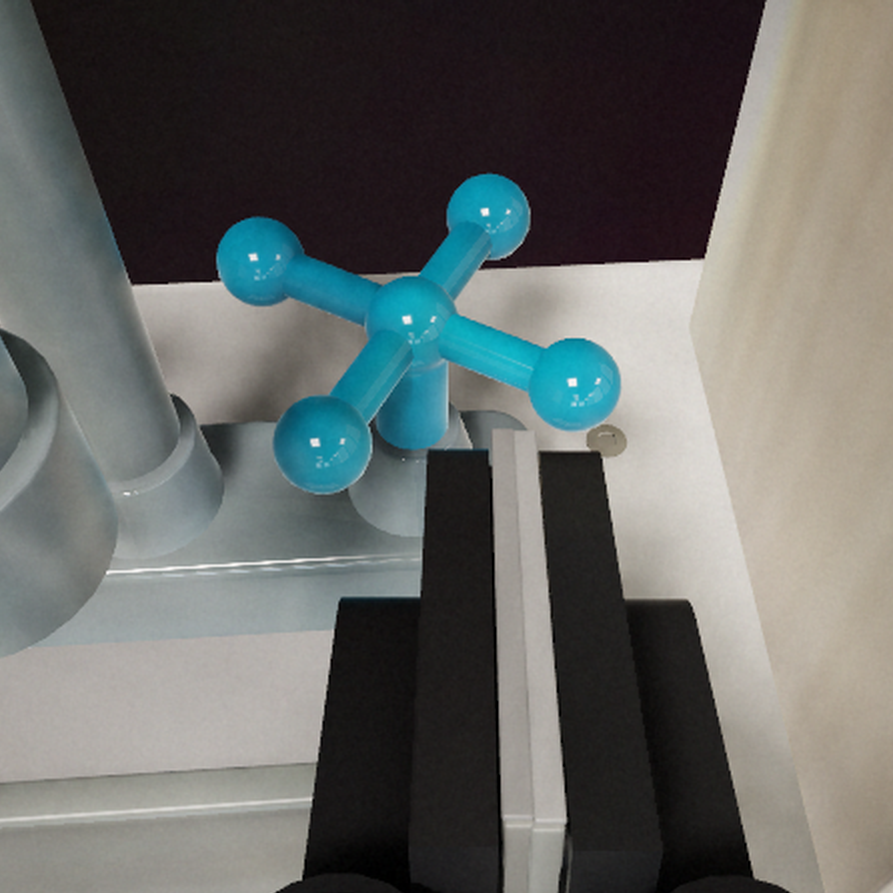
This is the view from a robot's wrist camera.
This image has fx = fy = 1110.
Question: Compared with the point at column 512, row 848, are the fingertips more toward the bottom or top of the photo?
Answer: Top

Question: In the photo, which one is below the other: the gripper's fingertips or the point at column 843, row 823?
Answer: The point at column 843, row 823

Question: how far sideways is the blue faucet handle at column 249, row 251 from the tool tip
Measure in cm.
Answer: 3.4 cm to the left

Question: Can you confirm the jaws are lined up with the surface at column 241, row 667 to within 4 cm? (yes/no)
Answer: No

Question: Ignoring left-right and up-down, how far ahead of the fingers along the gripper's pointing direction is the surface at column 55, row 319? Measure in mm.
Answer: 44 mm

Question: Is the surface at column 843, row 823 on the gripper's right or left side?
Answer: Right

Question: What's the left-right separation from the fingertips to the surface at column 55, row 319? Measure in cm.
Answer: 5.4 cm to the left

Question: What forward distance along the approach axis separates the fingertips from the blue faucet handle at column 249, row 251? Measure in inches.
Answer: 2.5 in

